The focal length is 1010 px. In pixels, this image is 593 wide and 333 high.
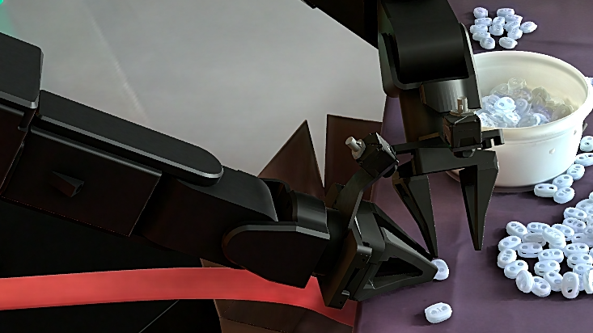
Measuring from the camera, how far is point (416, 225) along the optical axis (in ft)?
3.13

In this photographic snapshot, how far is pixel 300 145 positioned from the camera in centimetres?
153.1

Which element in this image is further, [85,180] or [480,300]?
[480,300]

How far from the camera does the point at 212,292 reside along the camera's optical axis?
93.6 cm

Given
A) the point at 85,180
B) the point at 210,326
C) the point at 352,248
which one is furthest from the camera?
the point at 210,326

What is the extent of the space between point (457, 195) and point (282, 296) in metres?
0.21

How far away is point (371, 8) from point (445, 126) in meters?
0.19

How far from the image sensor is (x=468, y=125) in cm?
77.8

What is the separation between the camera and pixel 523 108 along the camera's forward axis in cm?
102.4

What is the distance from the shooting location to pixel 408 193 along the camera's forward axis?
33.61 inches

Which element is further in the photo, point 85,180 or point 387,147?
point 387,147

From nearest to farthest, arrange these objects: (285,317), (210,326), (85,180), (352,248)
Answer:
(85,180) < (352,248) < (210,326) < (285,317)

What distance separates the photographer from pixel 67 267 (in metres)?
1.39

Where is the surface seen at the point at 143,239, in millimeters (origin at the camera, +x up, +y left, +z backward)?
(-57, 119, -795)

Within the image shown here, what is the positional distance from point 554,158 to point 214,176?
1.193 feet

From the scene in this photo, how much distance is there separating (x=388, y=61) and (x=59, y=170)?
0.958ft

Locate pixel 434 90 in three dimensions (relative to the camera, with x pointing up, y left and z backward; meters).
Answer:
(0.065, -0.116, -0.849)

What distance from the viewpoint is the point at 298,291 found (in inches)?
36.37

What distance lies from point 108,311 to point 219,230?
55.5 cm

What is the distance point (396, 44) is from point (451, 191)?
0.20 metres

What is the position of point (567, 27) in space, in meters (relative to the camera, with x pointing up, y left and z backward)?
(0.178, -0.346, -1.277)

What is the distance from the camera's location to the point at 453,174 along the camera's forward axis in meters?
1.01
